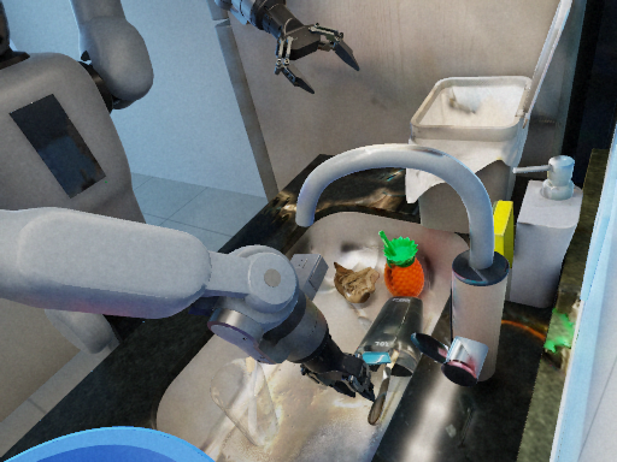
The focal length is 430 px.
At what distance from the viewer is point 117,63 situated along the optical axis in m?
0.76

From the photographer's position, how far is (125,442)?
289 millimetres

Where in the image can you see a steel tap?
(465, 321)

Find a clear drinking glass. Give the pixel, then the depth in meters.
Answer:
[229, 400], 0.674 meters

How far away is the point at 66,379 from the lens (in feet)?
6.13

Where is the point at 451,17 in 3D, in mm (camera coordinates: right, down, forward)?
(255, -382, 765)

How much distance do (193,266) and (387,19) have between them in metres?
0.67

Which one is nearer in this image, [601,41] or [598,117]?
[601,41]

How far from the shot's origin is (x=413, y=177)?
2.345ft

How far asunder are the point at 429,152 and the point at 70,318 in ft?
2.36

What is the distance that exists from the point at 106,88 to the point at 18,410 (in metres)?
1.67

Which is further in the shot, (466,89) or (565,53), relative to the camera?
(466,89)

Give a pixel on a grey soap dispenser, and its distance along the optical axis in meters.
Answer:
[546,221], 0.536 meters

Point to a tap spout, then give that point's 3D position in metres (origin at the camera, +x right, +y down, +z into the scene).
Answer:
(481,232), at (0.168, 0.002, 0.417)

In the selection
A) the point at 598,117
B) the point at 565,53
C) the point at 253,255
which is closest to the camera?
the point at 253,255

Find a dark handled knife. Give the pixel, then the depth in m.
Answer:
(374, 410), 0.685 m

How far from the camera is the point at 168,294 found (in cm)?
37.4

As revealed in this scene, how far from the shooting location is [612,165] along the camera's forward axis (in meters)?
0.36

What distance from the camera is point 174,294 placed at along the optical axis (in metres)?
0.38

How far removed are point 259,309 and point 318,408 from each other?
1.222ft

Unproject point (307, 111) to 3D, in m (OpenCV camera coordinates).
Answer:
(-0.002, -0.298, 1.067)

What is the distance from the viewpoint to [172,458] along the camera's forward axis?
0.27 m
